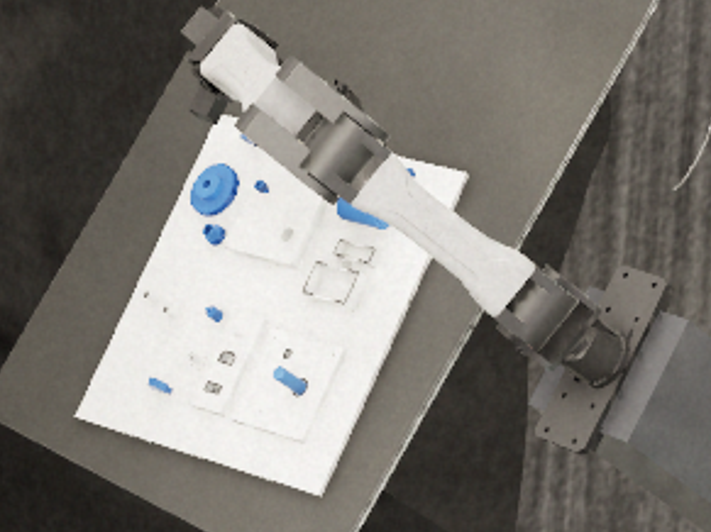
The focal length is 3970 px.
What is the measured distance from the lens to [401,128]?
436.5 centimetres

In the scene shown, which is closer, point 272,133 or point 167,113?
point 272,133

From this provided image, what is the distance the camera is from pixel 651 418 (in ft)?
13.185

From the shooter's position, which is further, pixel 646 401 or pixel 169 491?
pixel 169 491

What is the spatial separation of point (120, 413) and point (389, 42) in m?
0.510

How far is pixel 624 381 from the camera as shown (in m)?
4.036

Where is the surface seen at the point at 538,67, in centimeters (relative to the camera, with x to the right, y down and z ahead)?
(19.8, -21.5, 428.5)

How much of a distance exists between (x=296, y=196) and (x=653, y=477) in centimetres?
53.5

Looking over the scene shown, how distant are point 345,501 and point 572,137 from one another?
1.491 feet

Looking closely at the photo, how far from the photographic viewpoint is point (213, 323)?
4.395 metres

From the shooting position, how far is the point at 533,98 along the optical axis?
14.008 ft

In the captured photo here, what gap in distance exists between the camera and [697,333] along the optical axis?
4.036 meters

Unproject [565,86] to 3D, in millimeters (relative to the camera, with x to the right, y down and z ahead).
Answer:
(225, -192, 4251)

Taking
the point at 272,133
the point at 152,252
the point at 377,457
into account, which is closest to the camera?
the point at 272,133

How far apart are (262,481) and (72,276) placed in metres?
0.438

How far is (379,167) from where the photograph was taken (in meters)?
3.890

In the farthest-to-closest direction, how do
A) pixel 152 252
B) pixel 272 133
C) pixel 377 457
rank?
pixel 152 252 → pixel 377 457 → pixel 272 133

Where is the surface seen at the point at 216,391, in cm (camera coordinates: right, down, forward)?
(-15.2, 13.8, 435.2)

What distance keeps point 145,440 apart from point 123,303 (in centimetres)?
18.9

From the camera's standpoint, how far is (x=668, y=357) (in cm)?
401.6

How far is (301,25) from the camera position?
452.5cm

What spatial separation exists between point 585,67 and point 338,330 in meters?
0.389
